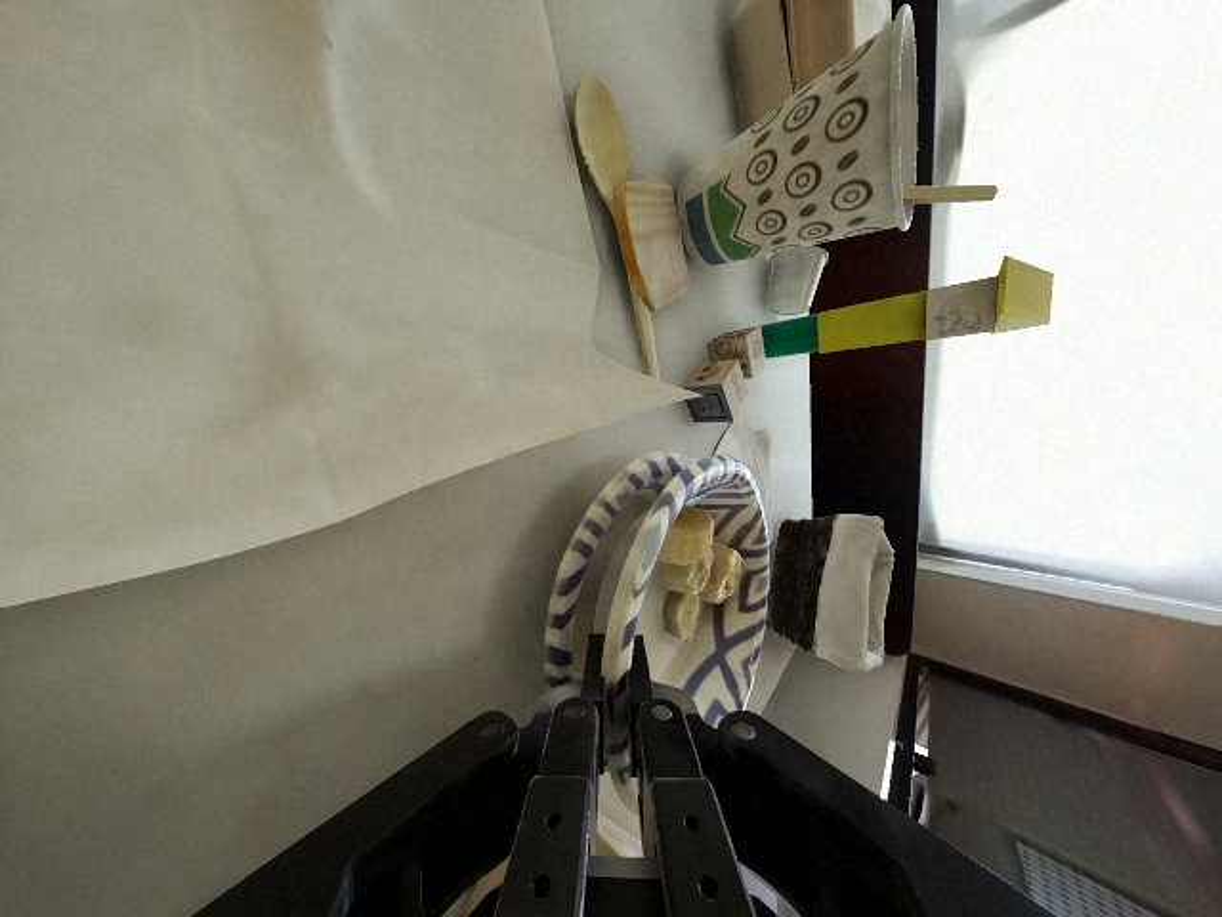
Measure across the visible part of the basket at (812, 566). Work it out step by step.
Real size ≈ 13.6 cm
Edge pixels: (822, 658), (837, 513)
Size in the image = sqrt((837 - 822)^2 + (658 - 513)^2) = 146 px
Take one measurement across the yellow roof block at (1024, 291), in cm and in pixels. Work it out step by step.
Real size ≈ 3.8 cm
Edge pixels: (1020, 330), (1028, 263)
Size in the image = sqrt((1028 - 1020)^2 + (330 - 263)^2) = 67 px
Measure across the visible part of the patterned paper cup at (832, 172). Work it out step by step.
Real size ≈ 8.3 cm
Edge pixels: (779, 105), (878, 231)
Size in the image = sqrt((878 - 779)^2 + (231 - 105)^2) = 160 px
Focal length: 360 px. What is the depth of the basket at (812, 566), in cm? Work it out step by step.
Distance = focal length * real size / size in the image = 360 * 13.6 / 146 = 33.5 cm
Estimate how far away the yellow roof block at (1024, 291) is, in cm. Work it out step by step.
Distance = focal length * real size / size in the image = 360 * 3.8 / 67 = 20.4 cm
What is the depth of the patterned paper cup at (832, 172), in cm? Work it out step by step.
Distance = focal length * real size / size in the image = 360 * 8.3 / 160 = 18.7 cm
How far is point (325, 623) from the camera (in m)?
0.110
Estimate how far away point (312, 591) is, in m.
0.107
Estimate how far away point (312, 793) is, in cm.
10.9
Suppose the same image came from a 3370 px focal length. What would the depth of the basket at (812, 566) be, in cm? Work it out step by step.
Distance = focal length * real size / size in the image = 3370 * 13.6 / 146 = 313.9 cm
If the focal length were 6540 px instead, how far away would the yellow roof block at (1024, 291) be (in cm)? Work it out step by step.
Distance = focal length * real size / size in the image = 6540 * 3.8 / 67 = 370.9 cm
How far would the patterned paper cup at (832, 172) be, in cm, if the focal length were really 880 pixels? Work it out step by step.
Distance = focal length * real size / size in the image = 880 * 8.3 / 160 = 45.7 cm
